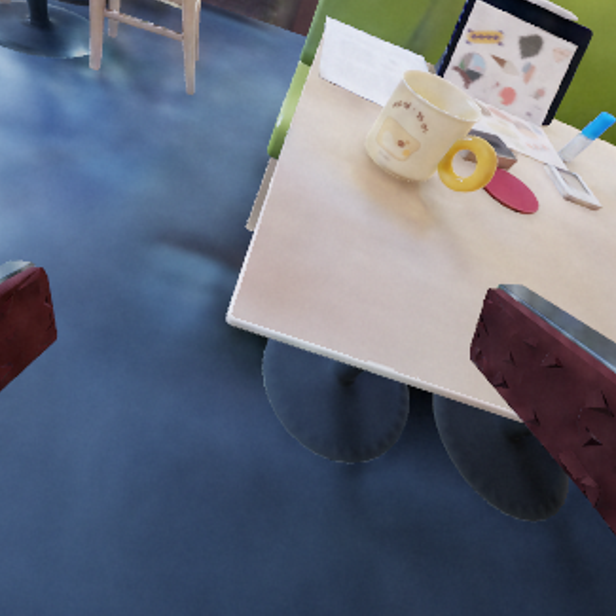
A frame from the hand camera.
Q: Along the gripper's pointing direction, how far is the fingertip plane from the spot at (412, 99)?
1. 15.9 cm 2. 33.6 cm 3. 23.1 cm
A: 2.
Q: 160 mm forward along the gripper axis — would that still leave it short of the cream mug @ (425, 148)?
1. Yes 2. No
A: 1.
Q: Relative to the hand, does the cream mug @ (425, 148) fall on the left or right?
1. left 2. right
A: 2.
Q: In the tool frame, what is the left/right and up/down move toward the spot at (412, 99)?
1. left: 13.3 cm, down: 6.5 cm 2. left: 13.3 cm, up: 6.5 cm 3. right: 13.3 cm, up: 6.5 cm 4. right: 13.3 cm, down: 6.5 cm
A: 3.
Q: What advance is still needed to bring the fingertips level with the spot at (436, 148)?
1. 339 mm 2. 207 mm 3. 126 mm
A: 1.
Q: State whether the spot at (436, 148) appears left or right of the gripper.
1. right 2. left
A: 1.
